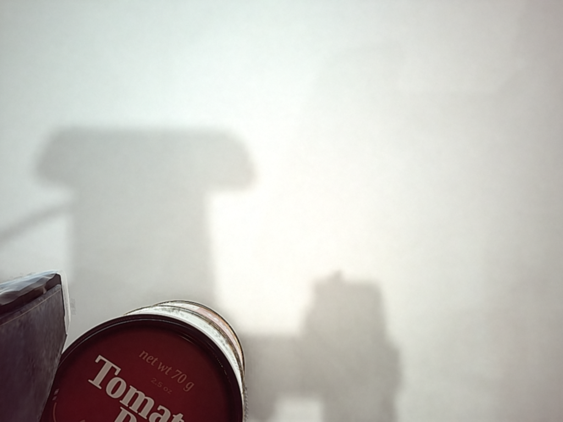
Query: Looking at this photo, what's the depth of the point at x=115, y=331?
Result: 13.3 centimeters
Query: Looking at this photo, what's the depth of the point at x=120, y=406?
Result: 13.1 centimeters
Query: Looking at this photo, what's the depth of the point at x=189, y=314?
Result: 16.6 centimeters
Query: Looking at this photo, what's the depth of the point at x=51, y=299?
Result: 7.9 centimeters
